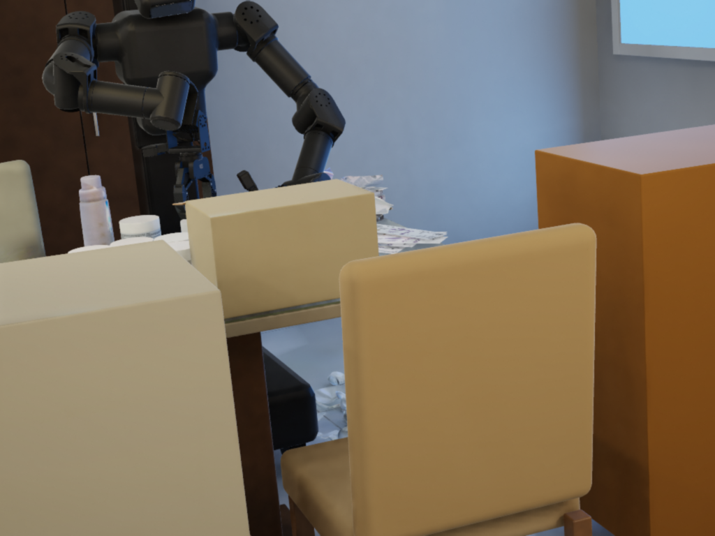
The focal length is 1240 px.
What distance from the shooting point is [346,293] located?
197.9cm

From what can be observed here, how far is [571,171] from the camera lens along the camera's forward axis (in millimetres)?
2756

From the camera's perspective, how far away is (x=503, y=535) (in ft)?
7.50

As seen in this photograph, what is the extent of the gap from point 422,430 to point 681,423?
0.82m

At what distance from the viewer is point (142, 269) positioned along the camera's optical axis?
2098 millimetres

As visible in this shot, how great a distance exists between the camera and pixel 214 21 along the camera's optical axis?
3.30 metres

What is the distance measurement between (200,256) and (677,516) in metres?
1.18

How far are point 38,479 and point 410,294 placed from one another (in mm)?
645

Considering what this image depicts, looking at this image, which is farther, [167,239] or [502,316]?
[167,239]

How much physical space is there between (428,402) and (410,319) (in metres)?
0.16

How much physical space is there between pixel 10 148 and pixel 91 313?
2.70 meters

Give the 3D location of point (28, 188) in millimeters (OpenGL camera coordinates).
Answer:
(-911, 219, -3425)

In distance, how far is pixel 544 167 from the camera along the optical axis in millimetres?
2870

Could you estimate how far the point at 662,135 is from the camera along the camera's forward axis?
9.727ft

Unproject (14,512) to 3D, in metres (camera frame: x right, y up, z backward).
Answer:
(-0.520, -0.371, -1.874)

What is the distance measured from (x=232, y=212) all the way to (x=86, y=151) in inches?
85.73

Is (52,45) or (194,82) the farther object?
(52,45)

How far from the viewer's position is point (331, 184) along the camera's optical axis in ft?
8.80

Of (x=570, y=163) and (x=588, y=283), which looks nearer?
(x=588, y=283)

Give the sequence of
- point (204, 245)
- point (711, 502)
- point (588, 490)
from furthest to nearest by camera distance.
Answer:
point (711, 502) > point (204, 245) > point (588, 490)

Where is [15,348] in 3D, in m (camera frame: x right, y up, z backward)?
(-0.504, -0.119, -1.826)

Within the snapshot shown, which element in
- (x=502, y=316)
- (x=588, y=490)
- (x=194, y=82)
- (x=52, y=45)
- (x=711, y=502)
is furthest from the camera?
(x=52, y=45)

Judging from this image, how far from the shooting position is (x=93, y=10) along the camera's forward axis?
4381 millimetres
